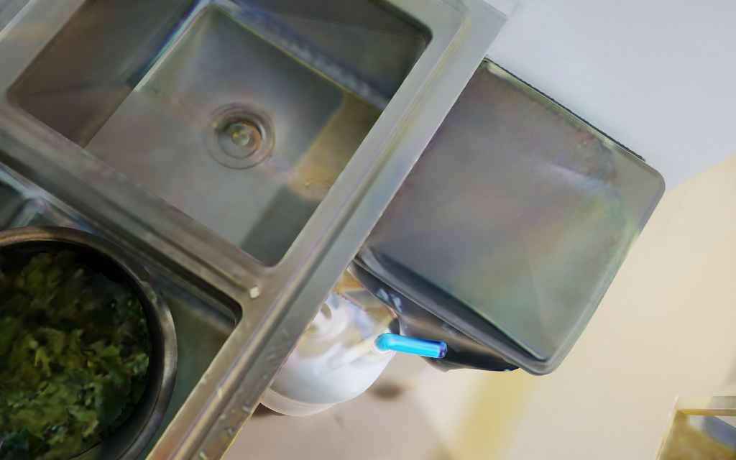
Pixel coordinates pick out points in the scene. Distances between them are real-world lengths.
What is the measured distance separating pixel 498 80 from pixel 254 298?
1.820ft

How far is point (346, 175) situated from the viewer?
87.0 centimetres

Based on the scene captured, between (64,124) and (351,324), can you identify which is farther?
(351,324)

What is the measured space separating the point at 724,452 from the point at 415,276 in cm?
108.1

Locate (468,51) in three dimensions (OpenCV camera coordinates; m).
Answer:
(0.134, -0.239, 0.924)

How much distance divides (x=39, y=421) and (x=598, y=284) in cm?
81.6

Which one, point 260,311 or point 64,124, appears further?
point 64,124

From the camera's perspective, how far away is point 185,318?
1.034 m

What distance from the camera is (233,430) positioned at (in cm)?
77.4

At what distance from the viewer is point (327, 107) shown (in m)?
1.148

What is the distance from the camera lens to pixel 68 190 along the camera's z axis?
2.704 ft

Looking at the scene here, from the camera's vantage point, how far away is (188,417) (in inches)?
30.67

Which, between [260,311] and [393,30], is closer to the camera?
[260,311]

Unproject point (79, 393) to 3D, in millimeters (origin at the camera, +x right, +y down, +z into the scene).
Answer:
(-378, 214, 905)

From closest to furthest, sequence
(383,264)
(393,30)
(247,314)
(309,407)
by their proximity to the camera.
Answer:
(247,314), (393,30), (383,264), (309,407)

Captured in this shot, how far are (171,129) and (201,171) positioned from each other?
0.279 ft

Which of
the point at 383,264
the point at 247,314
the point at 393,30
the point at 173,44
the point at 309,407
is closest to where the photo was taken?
the point at 247,314

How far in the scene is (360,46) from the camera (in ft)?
3.463

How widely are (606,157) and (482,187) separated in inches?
8.30

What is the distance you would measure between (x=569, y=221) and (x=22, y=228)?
31.17 inches

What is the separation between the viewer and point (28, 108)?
2.956 ft

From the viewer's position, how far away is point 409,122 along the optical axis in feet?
2.916

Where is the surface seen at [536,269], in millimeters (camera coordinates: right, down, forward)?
(259, 60, 1060)
